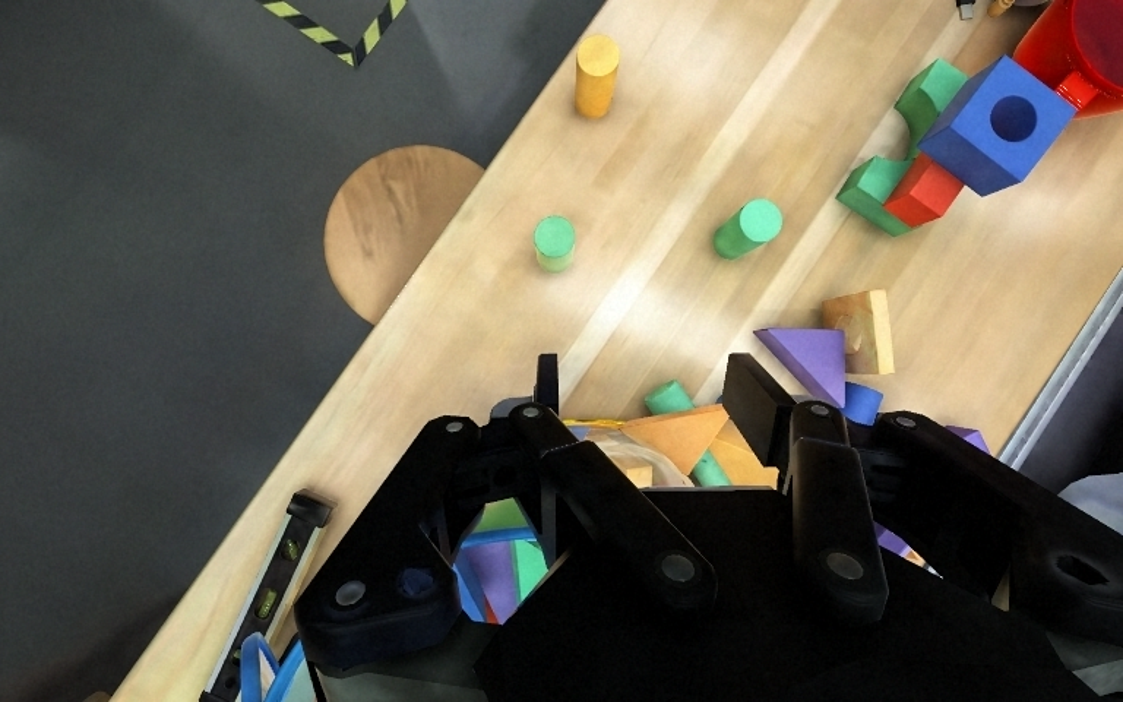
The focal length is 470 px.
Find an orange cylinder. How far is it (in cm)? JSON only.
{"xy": [594, 73], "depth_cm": 41.7}
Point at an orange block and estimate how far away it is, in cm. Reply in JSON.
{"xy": [864, 302], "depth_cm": 42.1}
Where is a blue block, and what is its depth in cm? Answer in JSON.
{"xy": [987, 111], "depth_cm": 38.2}
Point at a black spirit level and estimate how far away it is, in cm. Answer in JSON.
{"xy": [281, 576], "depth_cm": 46.2}
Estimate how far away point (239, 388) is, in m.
1.488
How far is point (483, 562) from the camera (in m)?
0.355
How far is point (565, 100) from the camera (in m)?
0.492
